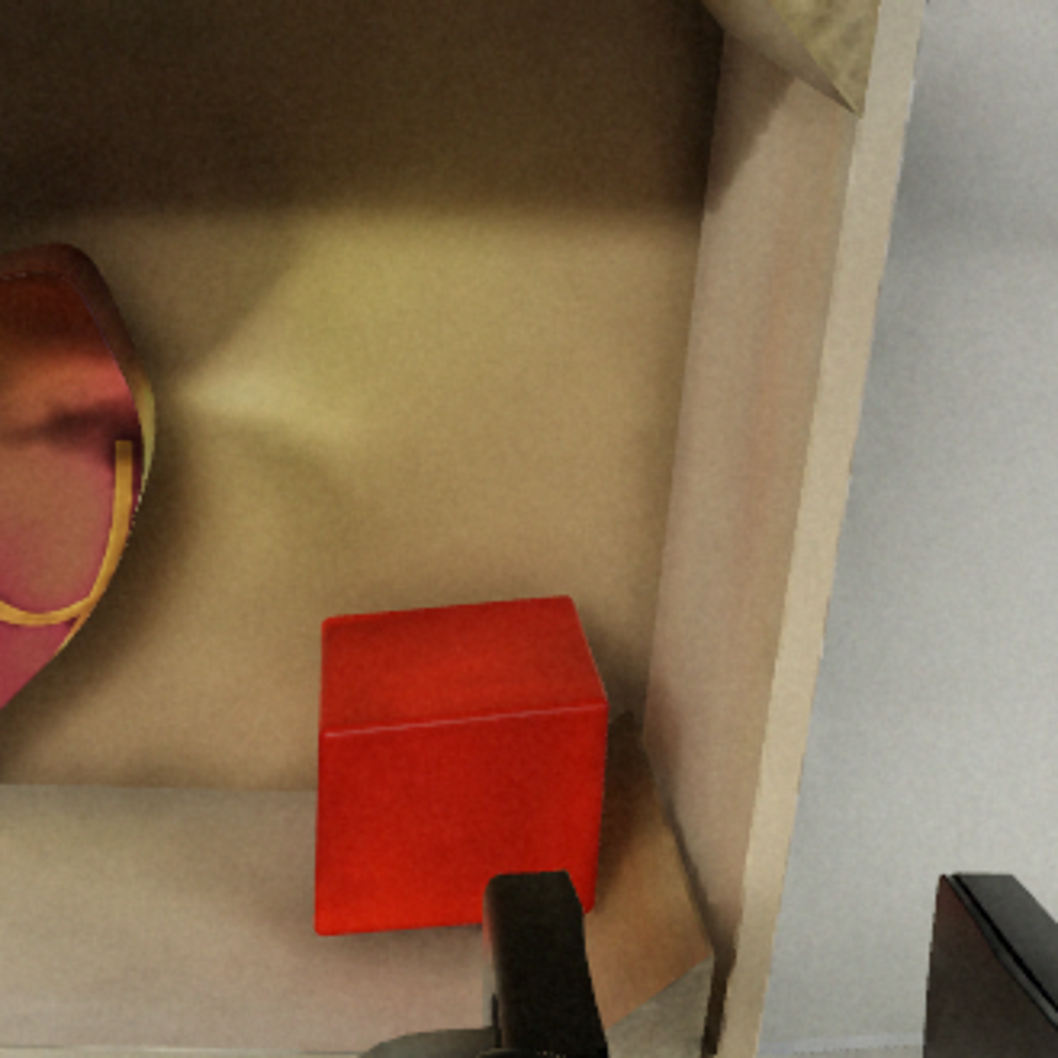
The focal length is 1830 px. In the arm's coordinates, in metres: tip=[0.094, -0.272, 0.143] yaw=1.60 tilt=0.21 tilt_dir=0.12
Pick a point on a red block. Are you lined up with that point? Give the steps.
Red block: at (448, 783)
Spot straight below the gripper: (616, 574)
Error right in the image ~ -0.024 m
Error up in the image ~ -0.010 m
Image right, in the arm's axes = (cos(yaw), sin(yaw)) = (cos(1.60), sin(1.60)) = (-0.029, 1.000)
Image up, in the arm's axes = (-sin(yaw), cos(yaw)) = (-1.000, -0.029)
Move = error right * image right + error up * image up = -0.024 * (-0.029, 1.000) + (-0.010) * (-1.000, -0.029) = (0.011, -0.024) m
New position = tip + move = (0.094, -0.272) + (0.011, -0.024) = (0.105, -0.296) m
Distance to move = sqrt(0.011**2 + (-0.024)**2) = 0.026 m
Lined up (within 0.02 m)? 0.026 >= 0.02, so no
